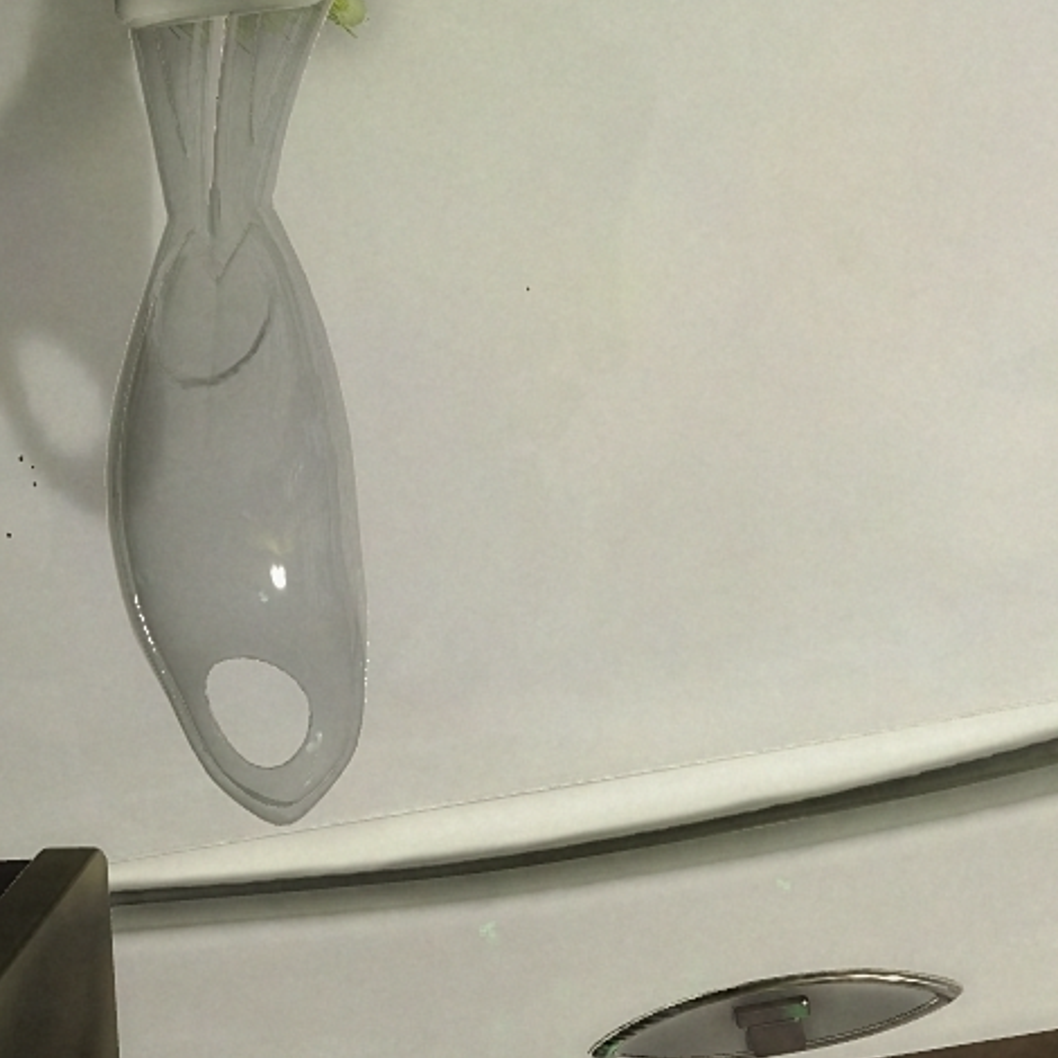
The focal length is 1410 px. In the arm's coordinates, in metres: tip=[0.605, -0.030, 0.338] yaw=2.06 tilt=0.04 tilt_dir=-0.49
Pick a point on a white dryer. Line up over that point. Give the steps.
White dryer: pixel (712, 987)
Spot straight below the gripper: (663, 350)
Gap right in the picture ≈ 0.016 m
Gap up in the picture ≈ -0.173 m
Picture right, in the arm's axes = (cos(yaw), sin(yaw)) = (cos(2.06), sin(2.06)) = (-0.470, 0.883)
Picture up, in the arm's axes = (-sin(yaw), cos(yaw)) = (-0.883, -0.470)
Move = gap right * picture right + gap up * picture up = 0.016 * (-0.470, 0.883) + (-0.173) * (-0.883, -0.470) = (0.145, 0.095) m
Target = tip + move = (0.605, -0.030) + (0.145, 0.095) = (0.750, 0.065) m
Distance to move = sqrt(0.145^2 + 0.095^2) = 0.173 m
Lined up to begin with (within 0.02 m)? 0.173 >= 0.02, so no
